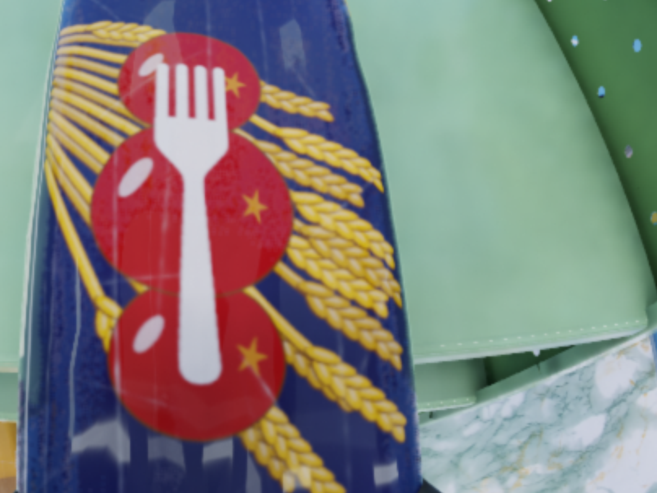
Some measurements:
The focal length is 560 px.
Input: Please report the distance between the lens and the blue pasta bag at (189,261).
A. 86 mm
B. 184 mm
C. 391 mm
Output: A
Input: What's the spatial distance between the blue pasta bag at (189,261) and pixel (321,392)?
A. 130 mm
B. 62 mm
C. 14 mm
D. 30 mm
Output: D
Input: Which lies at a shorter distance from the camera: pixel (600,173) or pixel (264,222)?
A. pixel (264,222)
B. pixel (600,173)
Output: A
